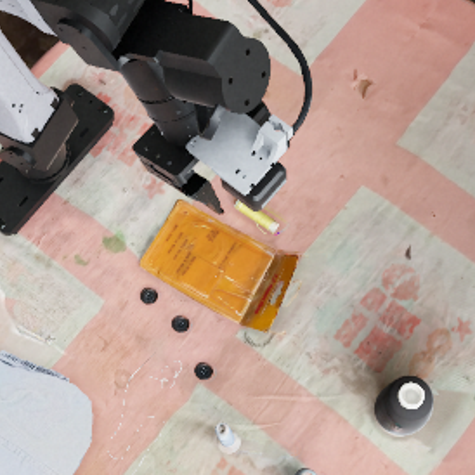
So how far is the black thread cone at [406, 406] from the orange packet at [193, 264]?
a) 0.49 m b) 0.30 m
b) 0.30 m
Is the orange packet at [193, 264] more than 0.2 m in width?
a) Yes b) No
b) No
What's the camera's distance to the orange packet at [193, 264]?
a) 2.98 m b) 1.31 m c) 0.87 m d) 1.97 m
b) 1.31 m
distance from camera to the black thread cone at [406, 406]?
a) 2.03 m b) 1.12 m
b) 1.12 m
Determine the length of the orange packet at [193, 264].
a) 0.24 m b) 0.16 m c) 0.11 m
b) 0.16 m
